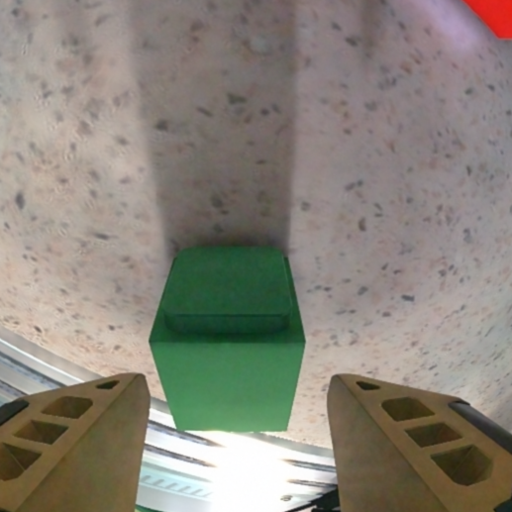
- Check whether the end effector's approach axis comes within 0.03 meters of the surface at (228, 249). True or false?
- False
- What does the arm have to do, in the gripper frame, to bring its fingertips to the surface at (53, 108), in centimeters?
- Left 4.6 centimeters, up 8.1 centimeters, forward 0.6 centimeters
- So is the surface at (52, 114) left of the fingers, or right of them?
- Left
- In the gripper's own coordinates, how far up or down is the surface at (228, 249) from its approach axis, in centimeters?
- Up 4.1 centimeters
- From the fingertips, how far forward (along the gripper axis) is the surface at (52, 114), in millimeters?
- 6 millimeters
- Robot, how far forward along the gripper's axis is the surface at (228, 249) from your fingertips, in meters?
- 0.008 meters
